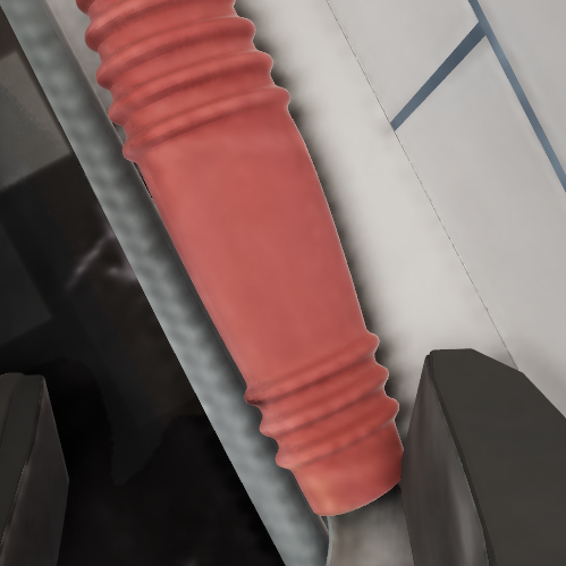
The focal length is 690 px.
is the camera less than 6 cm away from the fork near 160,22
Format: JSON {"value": false}
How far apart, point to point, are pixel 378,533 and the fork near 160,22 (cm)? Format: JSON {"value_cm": 7.4}
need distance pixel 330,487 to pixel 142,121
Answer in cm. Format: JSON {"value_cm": 5.4}
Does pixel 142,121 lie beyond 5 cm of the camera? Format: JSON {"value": true}
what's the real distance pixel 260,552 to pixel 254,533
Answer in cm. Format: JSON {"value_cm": 0.3}
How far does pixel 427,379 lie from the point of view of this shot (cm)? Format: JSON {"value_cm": 8.3}
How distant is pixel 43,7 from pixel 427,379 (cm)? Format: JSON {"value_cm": 7.3}
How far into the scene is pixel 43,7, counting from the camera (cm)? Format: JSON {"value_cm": 9.8}
